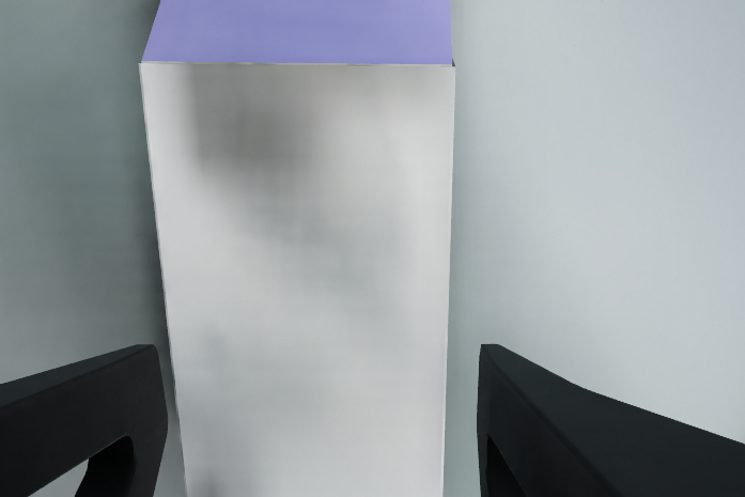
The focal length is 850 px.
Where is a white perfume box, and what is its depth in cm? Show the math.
Pixel: (299, 293)
Edge pixels: (160, 260), (449, 260)
Size in pixels = 449 − 160 = 289 px
Real size ≈ 5.1 cm
Distance = focal length × real size ÷ size in pixels = 850 × 5.1 ÷ 289 = 15.0 cm
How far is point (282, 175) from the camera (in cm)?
14.5
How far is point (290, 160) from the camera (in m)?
0.144
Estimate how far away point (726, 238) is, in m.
0.182
